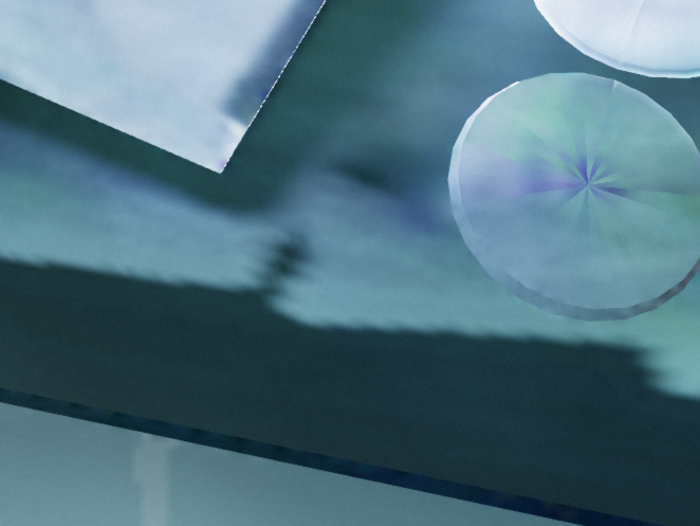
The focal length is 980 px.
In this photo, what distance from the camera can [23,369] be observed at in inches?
24.93

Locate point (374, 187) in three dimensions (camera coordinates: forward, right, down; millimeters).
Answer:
(378, 10, -29)

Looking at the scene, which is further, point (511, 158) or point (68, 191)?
point (68, 191)

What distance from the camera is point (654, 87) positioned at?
0.974 ft

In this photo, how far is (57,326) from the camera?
56.5 centimetres

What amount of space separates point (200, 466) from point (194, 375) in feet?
0.376

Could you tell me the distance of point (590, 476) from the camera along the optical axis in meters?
0.524

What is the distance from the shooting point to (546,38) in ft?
0.967

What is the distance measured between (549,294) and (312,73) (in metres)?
0.226

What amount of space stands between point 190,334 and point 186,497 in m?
0.236

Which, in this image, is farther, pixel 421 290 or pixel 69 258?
pixel 69 258

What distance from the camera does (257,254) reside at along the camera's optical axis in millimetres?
441

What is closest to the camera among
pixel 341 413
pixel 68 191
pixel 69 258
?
pixel 68 191

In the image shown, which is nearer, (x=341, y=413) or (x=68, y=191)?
(x=68, y=191)

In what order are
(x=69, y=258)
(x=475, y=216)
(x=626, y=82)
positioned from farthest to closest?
(x=69, y=258), (x=626, y=82), (x=475, y=216)

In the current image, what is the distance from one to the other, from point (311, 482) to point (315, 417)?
7.5cm

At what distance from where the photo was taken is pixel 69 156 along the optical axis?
1.386 feet

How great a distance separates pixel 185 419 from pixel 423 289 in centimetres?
25.6

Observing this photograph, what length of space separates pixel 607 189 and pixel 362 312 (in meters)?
0.326

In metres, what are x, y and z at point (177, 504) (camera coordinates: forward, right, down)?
(0.736, -0.128, 0.179)

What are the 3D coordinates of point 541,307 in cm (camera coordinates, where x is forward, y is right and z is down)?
(12.7, 2.5, 0.6)

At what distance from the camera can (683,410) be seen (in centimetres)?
44.2

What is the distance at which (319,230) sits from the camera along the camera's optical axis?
412mm
